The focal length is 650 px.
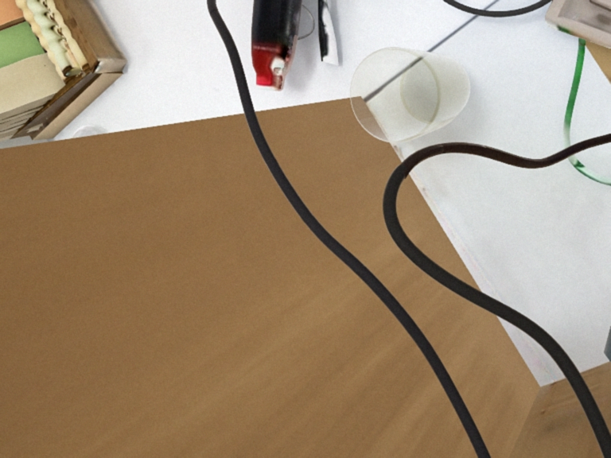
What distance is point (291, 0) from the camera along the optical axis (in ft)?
1.90

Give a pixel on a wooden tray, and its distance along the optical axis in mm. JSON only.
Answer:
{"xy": [96, 55], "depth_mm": 706}

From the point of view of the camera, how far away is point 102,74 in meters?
0.73

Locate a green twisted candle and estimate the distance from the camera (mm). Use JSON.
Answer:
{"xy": [59, 44], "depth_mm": 715}

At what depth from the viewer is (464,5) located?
1.715 feet

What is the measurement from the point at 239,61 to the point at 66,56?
39.8 cm

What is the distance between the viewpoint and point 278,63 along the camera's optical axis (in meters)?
0.59

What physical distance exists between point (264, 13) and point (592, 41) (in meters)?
0.27

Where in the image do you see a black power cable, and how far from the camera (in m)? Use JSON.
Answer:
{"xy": [394, 303], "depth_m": 0.334}

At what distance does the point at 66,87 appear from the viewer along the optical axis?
731 millimetres

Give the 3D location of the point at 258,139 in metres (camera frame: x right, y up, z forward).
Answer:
(-0.027, 0.051, 0.372)

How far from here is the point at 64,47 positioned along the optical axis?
717 mm

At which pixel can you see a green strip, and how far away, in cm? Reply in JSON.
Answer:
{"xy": [580, 56], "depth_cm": 51.4}

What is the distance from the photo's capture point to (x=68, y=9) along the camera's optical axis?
709mm

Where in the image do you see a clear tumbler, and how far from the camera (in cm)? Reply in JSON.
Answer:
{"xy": [397, 95], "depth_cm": 58.3}

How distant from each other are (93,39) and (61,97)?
7.8 cm

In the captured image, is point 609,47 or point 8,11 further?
point 8,11

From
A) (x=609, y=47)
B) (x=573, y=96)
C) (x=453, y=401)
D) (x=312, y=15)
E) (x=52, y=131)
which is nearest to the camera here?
(x=453, y=401)

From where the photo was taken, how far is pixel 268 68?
59.3 cm

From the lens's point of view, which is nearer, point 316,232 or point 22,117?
point 316,232

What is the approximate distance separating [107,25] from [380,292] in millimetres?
560

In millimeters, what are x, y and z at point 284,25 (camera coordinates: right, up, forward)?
(-19, 182, 582)
